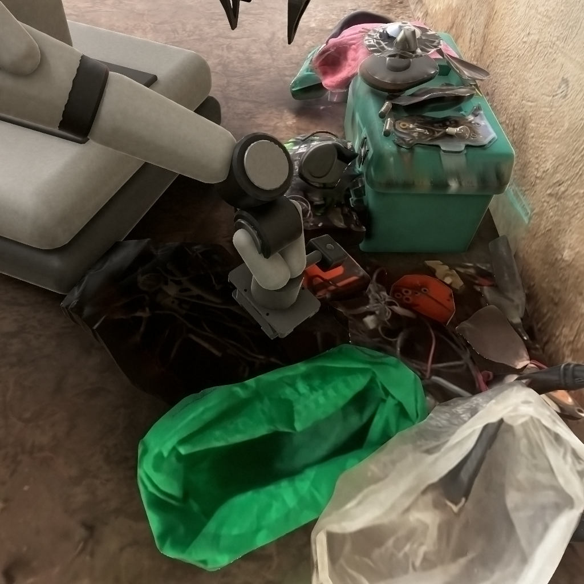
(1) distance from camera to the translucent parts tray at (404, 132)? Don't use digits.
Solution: seven hundred thirty-eight millimetres
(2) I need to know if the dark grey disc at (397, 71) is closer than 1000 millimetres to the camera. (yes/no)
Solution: yes
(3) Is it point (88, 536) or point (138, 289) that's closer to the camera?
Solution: point (88, 536)
